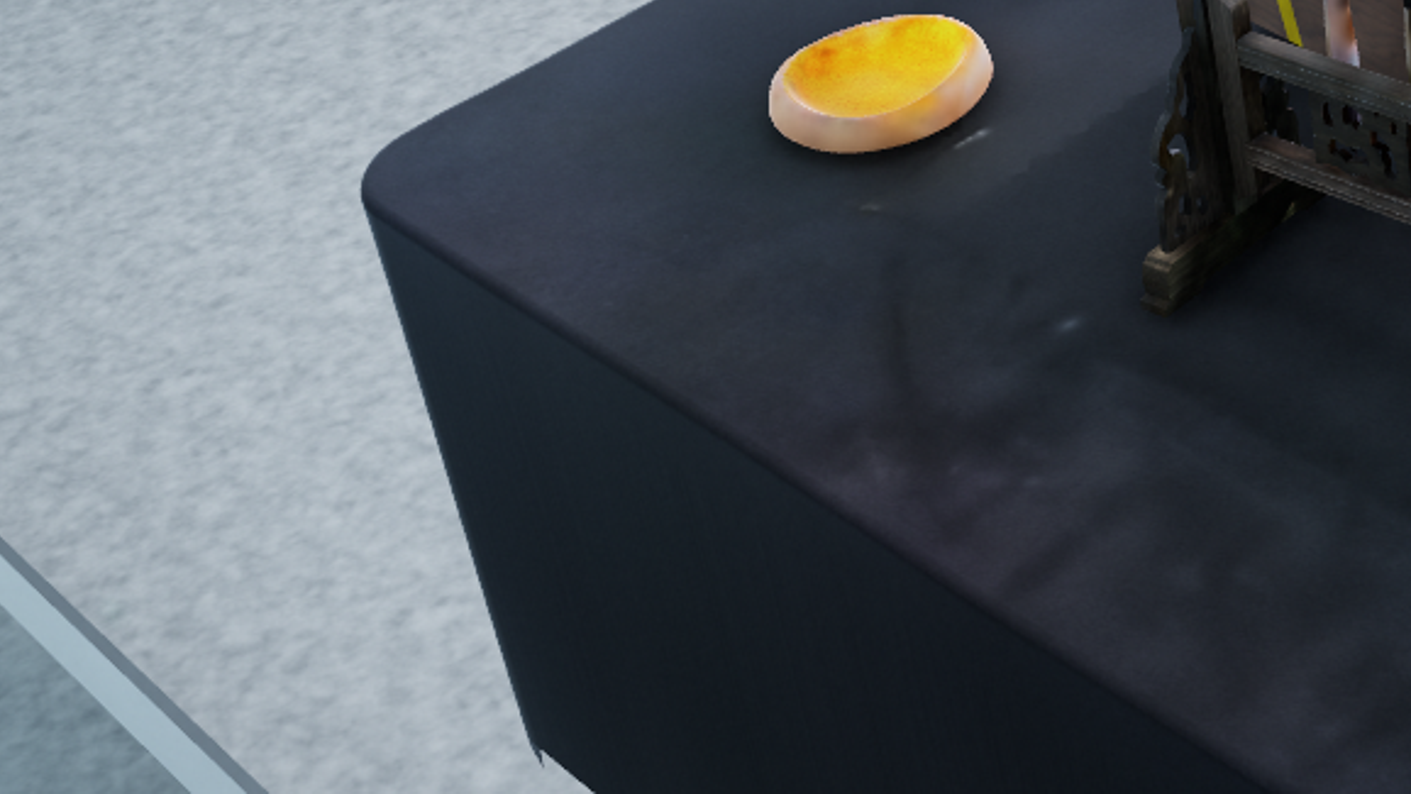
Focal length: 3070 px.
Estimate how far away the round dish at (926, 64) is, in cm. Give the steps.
Physical size ≈ 10.5 cm
Edge pixels: (769, 112), (990, 56)
Size in pixels = √((990 − 769)² + (112 − 56)²) = 228 px
Depth = focal length × physical size ÷ size in pixels = 3070 × 10.5 ÷ 228 = 141.4 cm
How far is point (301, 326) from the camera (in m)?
2.738
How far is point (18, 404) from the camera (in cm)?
271.4
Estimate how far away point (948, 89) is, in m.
1.392
